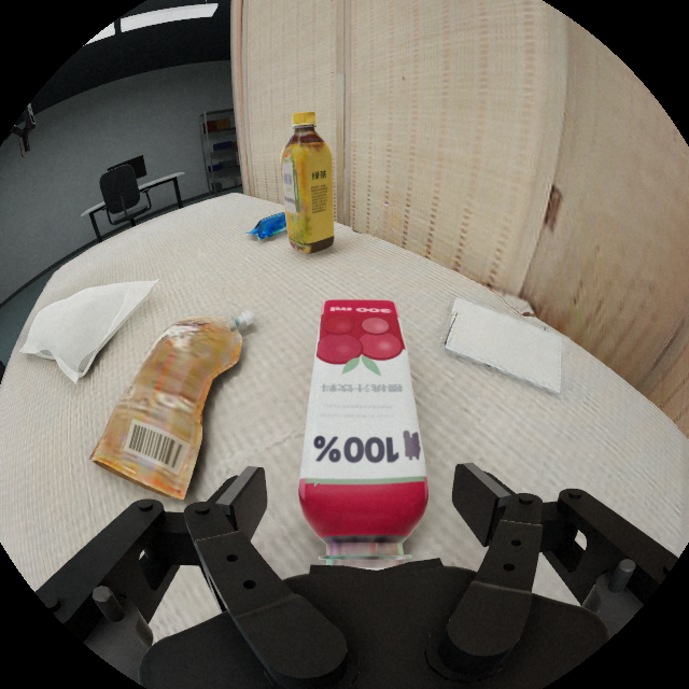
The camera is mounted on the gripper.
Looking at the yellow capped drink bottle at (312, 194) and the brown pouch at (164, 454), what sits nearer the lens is the brown pouch.
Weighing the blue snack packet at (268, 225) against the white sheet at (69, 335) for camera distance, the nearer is the white sheet.
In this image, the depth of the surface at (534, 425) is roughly 17.6 centimetres.
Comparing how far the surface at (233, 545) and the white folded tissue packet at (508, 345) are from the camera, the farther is the white folded tissue packet at (508, 345).
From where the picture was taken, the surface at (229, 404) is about 19.8 centimetres away.
